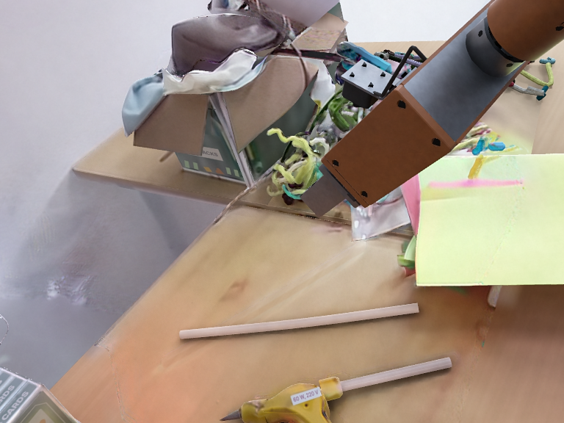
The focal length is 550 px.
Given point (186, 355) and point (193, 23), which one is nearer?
point (186, 355)

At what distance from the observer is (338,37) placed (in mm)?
1029

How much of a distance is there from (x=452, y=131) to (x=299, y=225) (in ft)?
1.834

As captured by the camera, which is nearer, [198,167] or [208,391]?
[208,391]

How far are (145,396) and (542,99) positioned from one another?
0.772 m

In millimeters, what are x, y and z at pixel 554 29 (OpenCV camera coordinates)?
(137, -91, 276)

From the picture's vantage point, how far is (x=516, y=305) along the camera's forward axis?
0.623 metres

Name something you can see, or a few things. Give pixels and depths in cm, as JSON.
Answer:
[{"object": "pale thin stick", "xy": [335, 317], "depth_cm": 66.6}, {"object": "yellow glue gun", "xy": [309, 405], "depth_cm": 56.6}]

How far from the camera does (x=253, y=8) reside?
0.948m

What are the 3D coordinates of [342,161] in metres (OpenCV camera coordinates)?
(0.038, -0.031, 0.344)

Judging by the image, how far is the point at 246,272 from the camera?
790 millimetres

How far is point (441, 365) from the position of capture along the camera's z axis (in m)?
0.578

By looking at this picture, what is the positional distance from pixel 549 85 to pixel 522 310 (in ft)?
1.624

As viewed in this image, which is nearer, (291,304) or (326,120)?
(291,304)

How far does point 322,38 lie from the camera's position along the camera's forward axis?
96.4 cm

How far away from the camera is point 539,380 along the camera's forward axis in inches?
21.55

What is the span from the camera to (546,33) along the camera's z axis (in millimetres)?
280

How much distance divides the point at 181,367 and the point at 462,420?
33.5cm
